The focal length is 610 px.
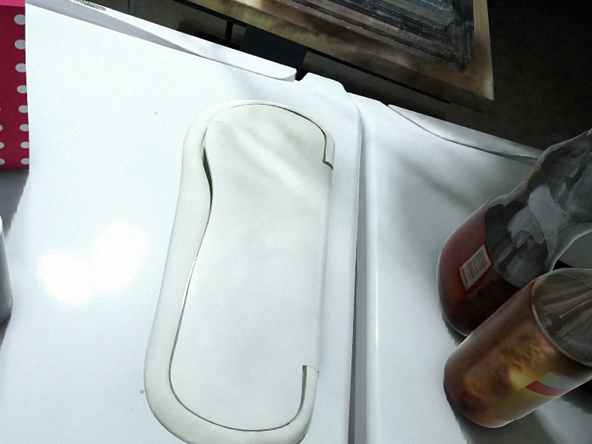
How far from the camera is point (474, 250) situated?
0.474m

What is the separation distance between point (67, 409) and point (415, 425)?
24.1 centimetres

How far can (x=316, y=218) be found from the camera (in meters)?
0.510

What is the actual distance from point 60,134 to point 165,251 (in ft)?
0.445

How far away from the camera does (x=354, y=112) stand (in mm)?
624

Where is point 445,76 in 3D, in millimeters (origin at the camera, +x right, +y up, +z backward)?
(216, 210, -879)

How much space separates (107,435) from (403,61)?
0.668 metres

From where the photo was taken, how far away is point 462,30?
36.33 inches

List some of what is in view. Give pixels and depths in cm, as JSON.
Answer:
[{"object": "white panel", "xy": [285, 224], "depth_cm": 49.4}, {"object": "clear bottle", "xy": [515, 351], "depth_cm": 39.4}]

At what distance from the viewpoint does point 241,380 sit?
1.329 feet

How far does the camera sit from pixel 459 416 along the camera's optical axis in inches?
18.11

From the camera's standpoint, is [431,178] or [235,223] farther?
[431,178]

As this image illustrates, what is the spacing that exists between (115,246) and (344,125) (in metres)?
0.264

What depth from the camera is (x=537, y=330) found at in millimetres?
376

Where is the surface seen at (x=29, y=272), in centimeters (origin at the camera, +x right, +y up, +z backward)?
(-18.3, -3.4, -41.8)

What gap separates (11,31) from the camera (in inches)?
14.33

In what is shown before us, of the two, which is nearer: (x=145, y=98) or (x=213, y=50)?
(x=145, y=98)

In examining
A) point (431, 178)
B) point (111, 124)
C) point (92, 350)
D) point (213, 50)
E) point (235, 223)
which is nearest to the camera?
point (92, 350)
